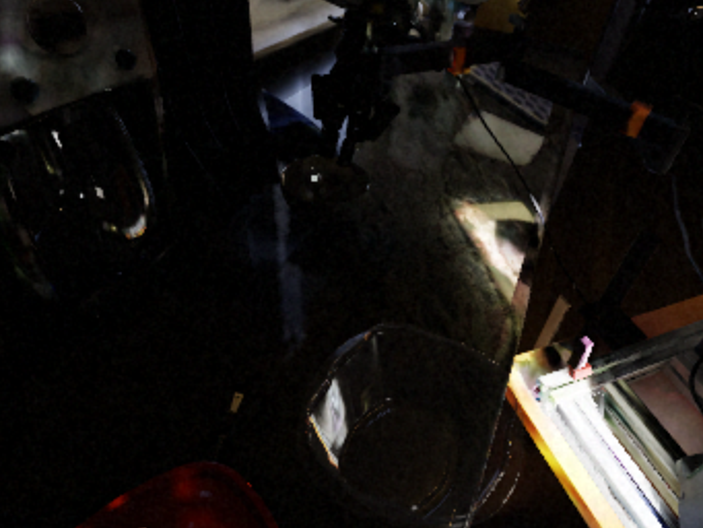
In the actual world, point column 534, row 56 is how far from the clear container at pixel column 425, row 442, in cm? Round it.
130
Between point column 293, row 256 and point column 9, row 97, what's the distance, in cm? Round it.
32
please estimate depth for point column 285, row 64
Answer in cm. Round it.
107
